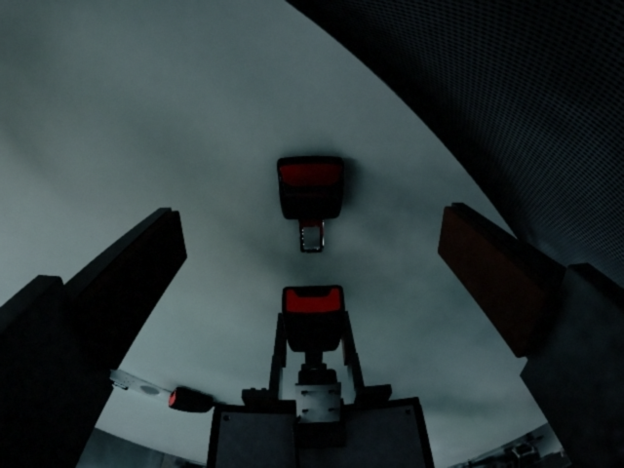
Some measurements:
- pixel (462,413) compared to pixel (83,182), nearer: pixel (83,182)
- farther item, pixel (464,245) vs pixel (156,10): pixel (156,10)
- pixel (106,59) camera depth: 17.5 centimetres
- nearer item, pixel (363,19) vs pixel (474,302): pixel (363,19)
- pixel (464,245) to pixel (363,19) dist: 19.4 centimetres
